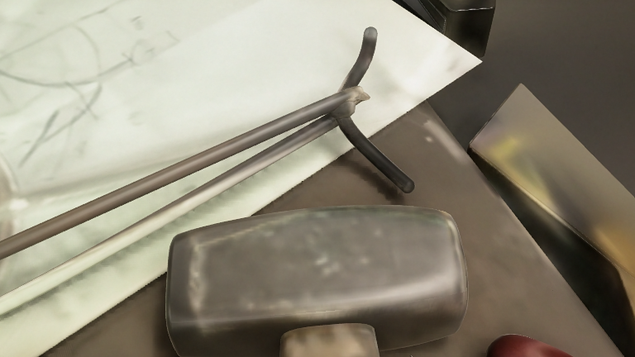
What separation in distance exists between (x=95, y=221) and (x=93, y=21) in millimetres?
134

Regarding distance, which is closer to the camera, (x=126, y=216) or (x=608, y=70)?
(x=126, y=216)

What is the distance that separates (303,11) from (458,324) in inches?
7.89

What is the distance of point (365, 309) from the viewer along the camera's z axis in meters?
0.223

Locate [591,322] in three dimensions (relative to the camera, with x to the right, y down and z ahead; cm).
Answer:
(10.2, 5.4, 26.1)

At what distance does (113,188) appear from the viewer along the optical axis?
0.984ft

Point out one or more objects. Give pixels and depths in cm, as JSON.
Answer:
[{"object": "hammer", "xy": [338, 259], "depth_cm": 23.1}]

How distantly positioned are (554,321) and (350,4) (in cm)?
19.9

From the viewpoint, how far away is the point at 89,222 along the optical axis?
0.949ft

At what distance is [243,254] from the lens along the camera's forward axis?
9.21 inches

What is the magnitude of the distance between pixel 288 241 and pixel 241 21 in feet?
0.564

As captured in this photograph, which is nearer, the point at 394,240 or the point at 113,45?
the point at 394,240

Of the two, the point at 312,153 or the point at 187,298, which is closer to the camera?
the point at 187,298

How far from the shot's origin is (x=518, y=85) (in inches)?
13.47

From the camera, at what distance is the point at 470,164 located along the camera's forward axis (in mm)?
309

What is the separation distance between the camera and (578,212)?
0.297 metres

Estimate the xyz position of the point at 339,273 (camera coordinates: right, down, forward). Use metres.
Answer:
(0.007, 0.031, 0.229)

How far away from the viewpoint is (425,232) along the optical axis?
23.8 cm
